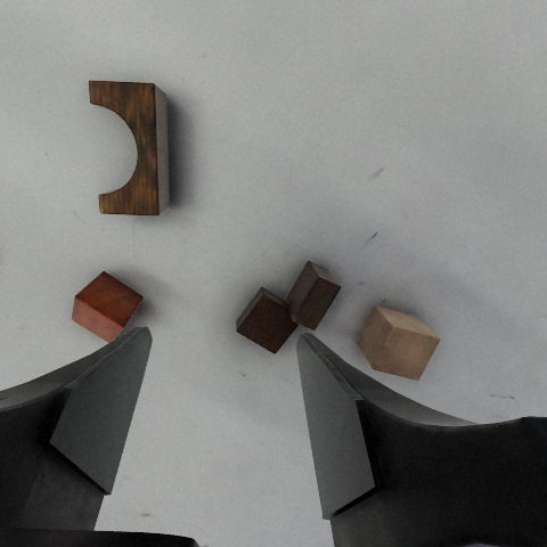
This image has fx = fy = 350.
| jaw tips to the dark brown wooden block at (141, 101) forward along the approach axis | 0.081 m |
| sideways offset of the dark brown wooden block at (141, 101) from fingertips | left 0.040 m |
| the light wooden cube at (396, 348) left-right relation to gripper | right |
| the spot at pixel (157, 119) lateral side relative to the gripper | left |
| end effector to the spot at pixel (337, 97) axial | 0.113 m |
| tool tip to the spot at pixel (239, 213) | 0.082 m |
